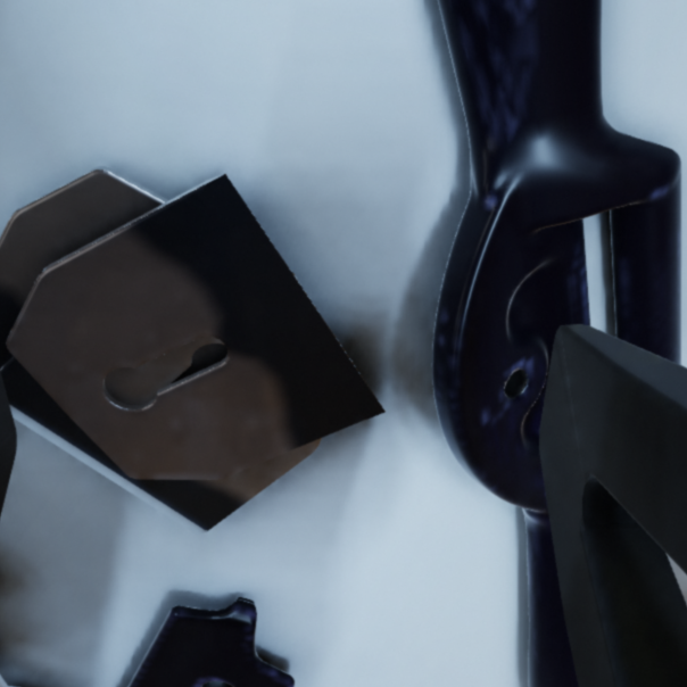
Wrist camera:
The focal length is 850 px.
Question: Find the depth of the spot at pixel (233, 19). (Unit: cm)
Answer: around 10.2 centimetres

Question: What's the distance to the spot at pixel (524, 631) from the camera position? (Unit: cm)
Answer: around 16.9 centimetres

Question: Estimate the real-world distance between the spot at pixel (524, 631) and the metal blade at pixel (274, 403). (Unit: cm)
Answer: around 7.8 centimetres

Question: Measured from the camera, is the metal blade at pixel (274, 403) farther than the spot at pixel (510, 65)?
Answer: yes

Question: Is the spot at pixel (497, 35) further back in the scene than the spot at pixel (63, 685)?
Answer: no

Question: Please tell me the depth of the spot at pixel (364, 547) as seen from the camera. (Unit: cm)
Answer: around 15.5 centimetres

Question: Find the real distance, not the image one, between the spot at pixel (497, 35) and the spot at pixel (134, 448). (Unit: cm)
Answer: around 8.2 centimetres

